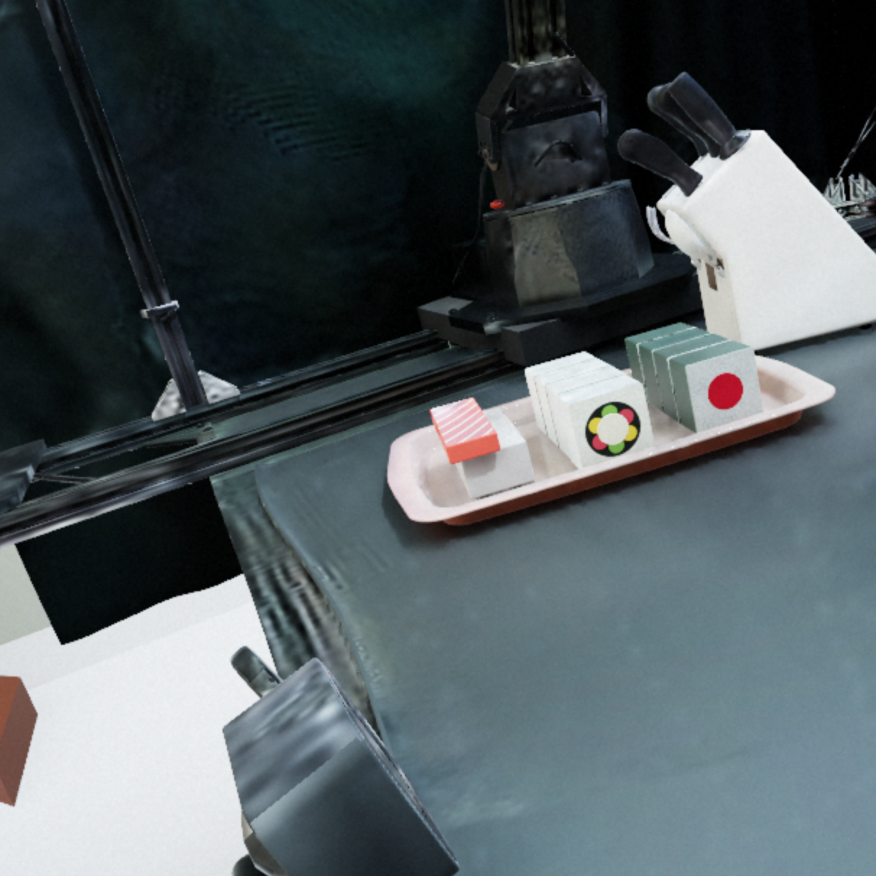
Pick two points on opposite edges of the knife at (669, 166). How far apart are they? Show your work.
Physical size: about 5.6 cm
Edges: (620, 136), (699, 184)
Size in pixels = sqrt((699 - 620)^2 + (184 - 136)^2) = 92 px
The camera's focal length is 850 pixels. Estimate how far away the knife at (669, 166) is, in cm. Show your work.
Depth = focal length * physical size / size in pixels = 850 * 5.6 / 92 = 51.7 cm
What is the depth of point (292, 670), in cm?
31.2
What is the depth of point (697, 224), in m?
0.512
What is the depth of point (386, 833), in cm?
17.6
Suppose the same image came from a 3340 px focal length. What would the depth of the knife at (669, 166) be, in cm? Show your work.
Depth = focal length * physical size / size in pixels = 3340 * 5.6 / 92 = 203.3 cm
